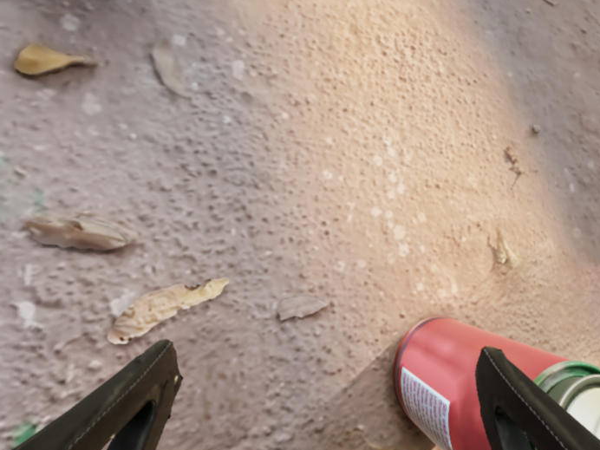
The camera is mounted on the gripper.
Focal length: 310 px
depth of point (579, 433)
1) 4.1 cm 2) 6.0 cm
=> 2
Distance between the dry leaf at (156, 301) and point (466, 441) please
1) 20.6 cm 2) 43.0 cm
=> 1
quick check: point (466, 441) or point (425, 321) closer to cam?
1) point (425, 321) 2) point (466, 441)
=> 2
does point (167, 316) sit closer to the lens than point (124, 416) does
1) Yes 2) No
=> 2
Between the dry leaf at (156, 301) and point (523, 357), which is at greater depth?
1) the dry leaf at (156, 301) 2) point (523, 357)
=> 1
